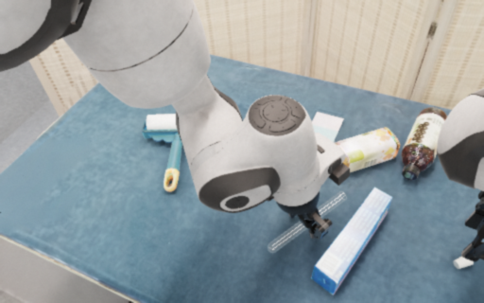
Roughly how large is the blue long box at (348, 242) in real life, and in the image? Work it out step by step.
Real span ~ 21.6 cm
Opposite edges: (320, 285), (382, 192)
Apparent span = sqrt((382 - 320)**2 + (285 - 192)**2) = 112 px
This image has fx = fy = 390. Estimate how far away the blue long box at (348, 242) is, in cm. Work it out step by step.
Depth = focal length * real span / apparent span = 390 * 21.6 / 112 = 75.2 cm
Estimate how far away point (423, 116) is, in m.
0.875
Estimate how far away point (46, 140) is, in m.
0.974
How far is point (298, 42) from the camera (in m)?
1.488
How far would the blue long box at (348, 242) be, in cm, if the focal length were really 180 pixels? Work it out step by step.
Depth = focal length * real span / apparent span = 180 * 21.6 / 112 = 34.7 cm
